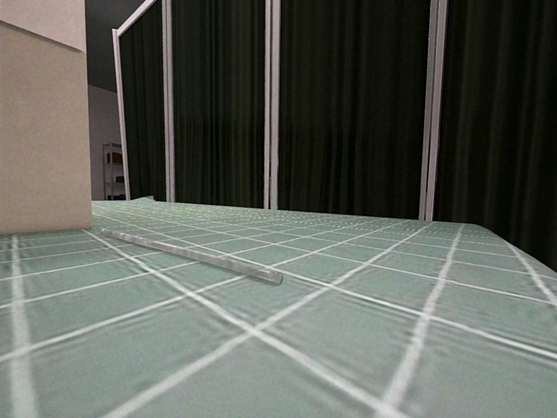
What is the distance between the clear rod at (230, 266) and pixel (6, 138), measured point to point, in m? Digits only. 0.254
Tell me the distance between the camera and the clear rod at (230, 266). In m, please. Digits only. 0.121
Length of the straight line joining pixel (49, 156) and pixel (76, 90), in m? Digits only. 0.075
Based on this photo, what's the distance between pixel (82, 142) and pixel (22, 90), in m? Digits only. 0.058
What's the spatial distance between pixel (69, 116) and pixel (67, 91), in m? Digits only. 0.024
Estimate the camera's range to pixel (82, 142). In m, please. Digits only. 0.243
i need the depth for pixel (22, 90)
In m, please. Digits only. 0.209
